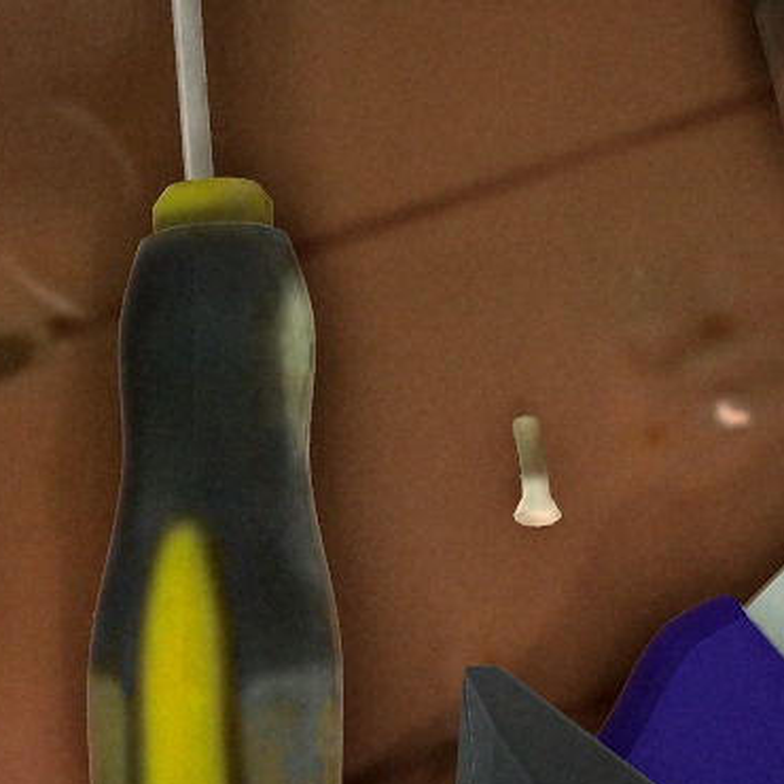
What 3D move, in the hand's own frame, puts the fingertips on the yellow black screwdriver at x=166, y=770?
Left: 0.002 metres, down: 0.013 metres, forward: 0.012 metres
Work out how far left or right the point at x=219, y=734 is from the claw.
Right: 0.003 metres
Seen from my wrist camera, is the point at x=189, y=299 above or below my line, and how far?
Up: 0.025 metres
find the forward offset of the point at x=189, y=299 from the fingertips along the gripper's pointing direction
Roughly 0.039 metres
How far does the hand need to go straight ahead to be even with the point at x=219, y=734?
Roughly 0.013 metres
